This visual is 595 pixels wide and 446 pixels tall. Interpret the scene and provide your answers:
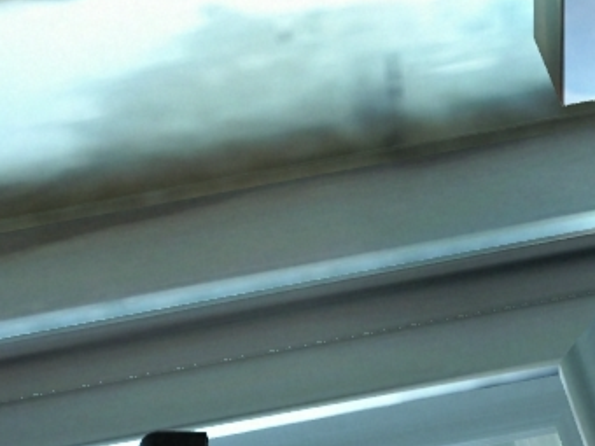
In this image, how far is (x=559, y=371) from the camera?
32.6 centimetres

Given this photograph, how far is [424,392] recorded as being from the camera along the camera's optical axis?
32.4 centimetres

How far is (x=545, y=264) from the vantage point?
34.2 centimetres

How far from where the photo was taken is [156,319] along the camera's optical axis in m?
0.34

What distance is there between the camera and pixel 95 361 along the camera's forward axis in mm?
338

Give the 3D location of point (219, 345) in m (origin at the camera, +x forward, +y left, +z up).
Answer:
(0.337, 0.017, -0.026)

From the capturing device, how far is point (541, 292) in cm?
33.7

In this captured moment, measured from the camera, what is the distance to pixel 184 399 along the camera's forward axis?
0.33 m

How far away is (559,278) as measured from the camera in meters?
0.34

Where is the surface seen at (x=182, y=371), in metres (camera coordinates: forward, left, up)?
(0.333, 0.024, -0.031)

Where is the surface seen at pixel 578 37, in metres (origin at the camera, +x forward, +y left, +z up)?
(0.261, -0.046, 0.031)

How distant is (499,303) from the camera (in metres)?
0.34
